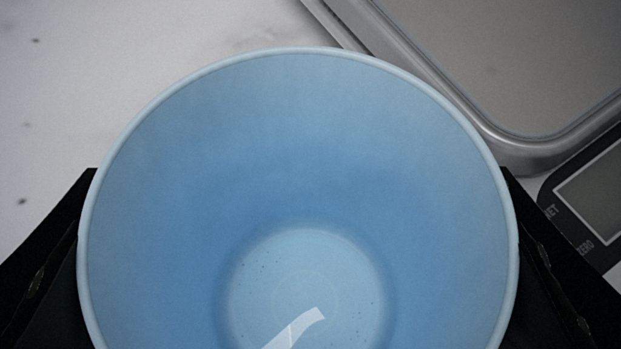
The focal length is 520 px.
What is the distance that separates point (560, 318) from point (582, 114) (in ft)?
0.310

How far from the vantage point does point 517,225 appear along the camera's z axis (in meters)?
0.090

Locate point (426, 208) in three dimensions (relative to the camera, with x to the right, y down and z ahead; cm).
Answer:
(2.7, 0.8, 12.3)

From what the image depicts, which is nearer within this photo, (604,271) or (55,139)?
(604,271)

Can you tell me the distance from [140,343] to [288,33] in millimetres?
144

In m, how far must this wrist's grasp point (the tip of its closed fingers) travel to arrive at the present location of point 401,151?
0.026

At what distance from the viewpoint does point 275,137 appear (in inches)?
5.05

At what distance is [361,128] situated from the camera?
121 millimetres

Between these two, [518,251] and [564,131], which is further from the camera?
[564,131]

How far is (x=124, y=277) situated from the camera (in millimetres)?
99

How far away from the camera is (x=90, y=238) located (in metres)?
0.089

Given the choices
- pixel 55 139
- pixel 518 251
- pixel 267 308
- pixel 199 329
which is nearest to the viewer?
pixel 518 251

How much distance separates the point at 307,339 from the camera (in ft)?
0.508

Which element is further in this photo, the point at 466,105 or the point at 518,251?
the point at 466,105

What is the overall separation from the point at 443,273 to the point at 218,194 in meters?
0.060

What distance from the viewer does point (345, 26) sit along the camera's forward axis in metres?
0.183

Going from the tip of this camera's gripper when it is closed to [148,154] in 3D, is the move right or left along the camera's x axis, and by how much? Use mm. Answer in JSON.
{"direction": "left", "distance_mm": 30}

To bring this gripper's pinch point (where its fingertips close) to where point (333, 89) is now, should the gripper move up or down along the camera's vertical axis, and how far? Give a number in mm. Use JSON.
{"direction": "up", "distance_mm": 23}

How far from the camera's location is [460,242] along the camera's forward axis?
10.8cm

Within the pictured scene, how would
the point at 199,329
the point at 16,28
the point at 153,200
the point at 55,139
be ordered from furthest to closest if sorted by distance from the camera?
the point at 16,28, the point at 55,139, the point at 199,329, the point at 153,200

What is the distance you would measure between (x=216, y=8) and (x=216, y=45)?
18 millimetres

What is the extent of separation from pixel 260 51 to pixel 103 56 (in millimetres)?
126

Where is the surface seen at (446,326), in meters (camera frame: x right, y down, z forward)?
(0.028, 0.031, 0.107)

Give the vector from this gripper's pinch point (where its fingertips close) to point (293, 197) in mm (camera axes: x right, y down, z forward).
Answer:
(-3, 2, 45)

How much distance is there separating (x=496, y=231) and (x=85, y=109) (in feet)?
0.523

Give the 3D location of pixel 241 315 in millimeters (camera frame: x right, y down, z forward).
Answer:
(-21, 43, 159)

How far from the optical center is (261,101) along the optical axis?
115mm
